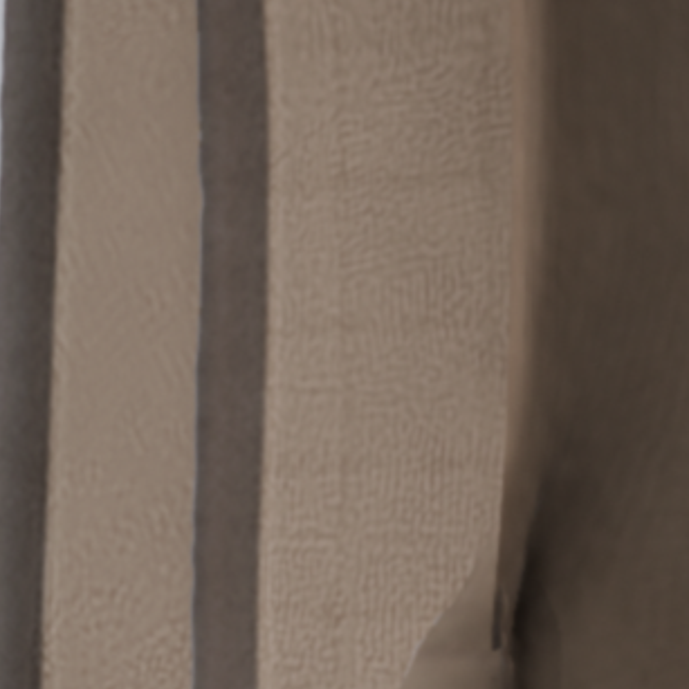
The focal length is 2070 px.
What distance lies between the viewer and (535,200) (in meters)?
0.174

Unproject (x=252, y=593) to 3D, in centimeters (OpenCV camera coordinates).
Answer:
(-1.9, 5.1, 42.0)

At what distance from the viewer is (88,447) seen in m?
0.447

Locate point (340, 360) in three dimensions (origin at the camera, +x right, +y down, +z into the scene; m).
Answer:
(-0.001, 0.003, 0.415)

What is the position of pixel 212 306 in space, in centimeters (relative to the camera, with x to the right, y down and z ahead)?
(-2.7, -0.8, 43.3)

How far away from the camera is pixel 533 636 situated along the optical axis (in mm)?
178

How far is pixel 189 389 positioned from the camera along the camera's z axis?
17.11 inches

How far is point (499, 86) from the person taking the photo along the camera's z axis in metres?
0.402

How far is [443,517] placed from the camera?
398 mm

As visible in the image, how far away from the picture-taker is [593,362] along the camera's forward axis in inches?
6.98

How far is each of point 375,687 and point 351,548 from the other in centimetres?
2.8

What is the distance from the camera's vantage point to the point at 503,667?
0.165 meters

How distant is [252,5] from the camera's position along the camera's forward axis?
17.16 inches
